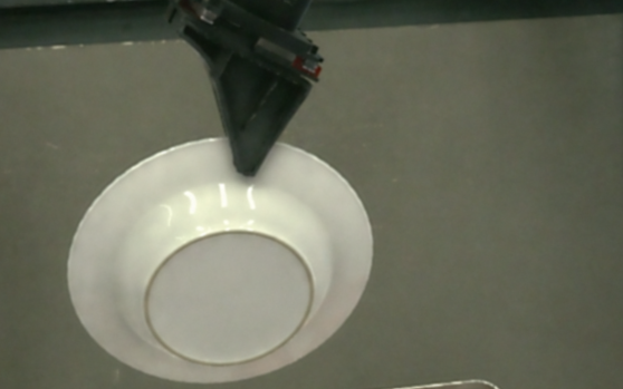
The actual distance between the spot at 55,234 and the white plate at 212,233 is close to 0.41 m.
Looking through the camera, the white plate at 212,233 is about 1.84 m away.
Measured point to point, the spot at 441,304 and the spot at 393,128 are 0.16 m apart.
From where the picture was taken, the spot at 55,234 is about 2.23 m away.
